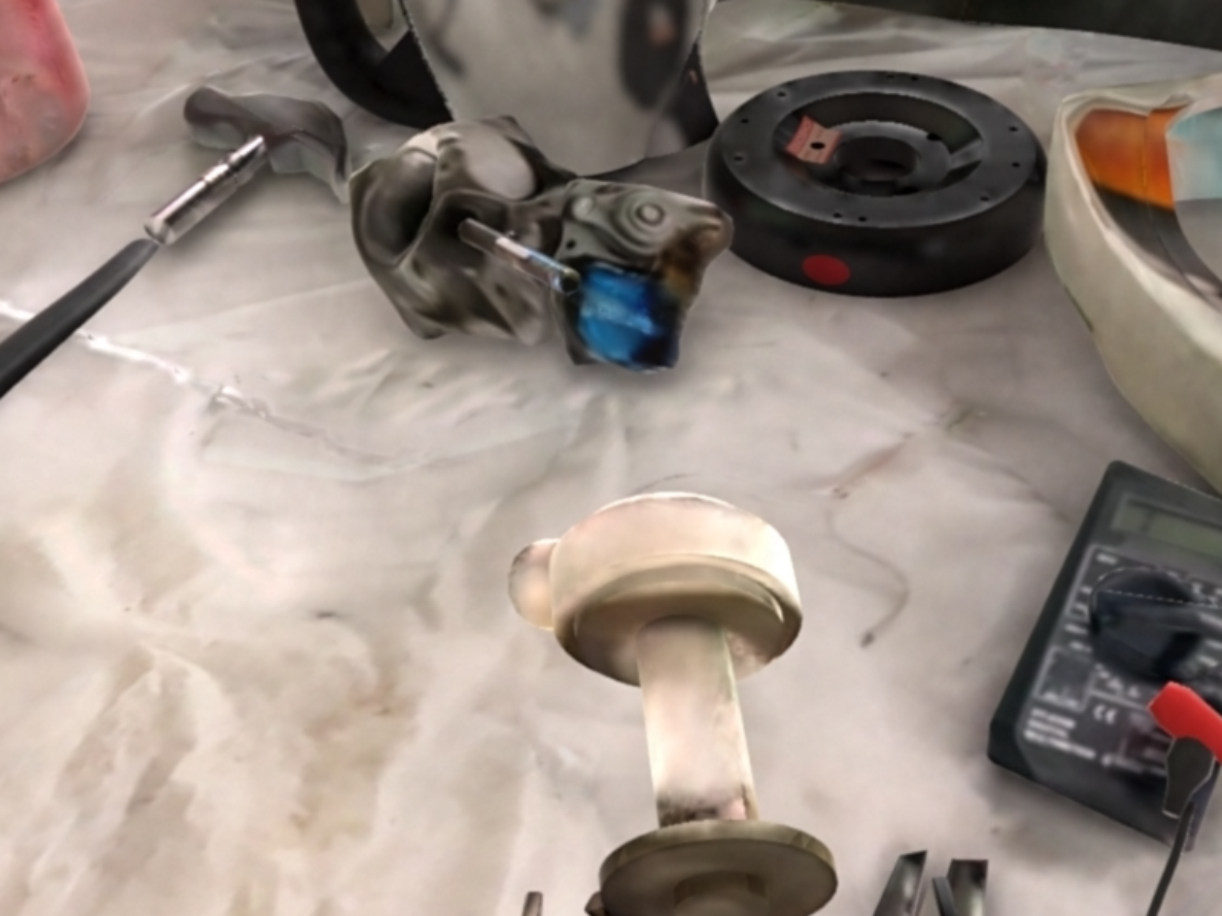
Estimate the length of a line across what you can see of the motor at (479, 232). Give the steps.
Physical span ~ 14.9 cm
Edge pixels: (350, 176), (684, 322)
Span in pixels = sqrt((684 - 350)**2 + (322 - 176)**2) = 365 px
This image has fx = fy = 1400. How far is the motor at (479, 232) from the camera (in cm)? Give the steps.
Depth = focal length * physical span / span in pixels = 1400 * 14.9 / 365 = 57.2 cm
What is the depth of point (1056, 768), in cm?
41.8
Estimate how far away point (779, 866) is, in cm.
14.2
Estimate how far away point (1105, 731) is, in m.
0.42
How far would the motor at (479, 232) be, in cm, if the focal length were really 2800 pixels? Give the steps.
Depth = focal length * physical span / span in pixels = 2800 * 14.9 / 365 = 114.3 cm
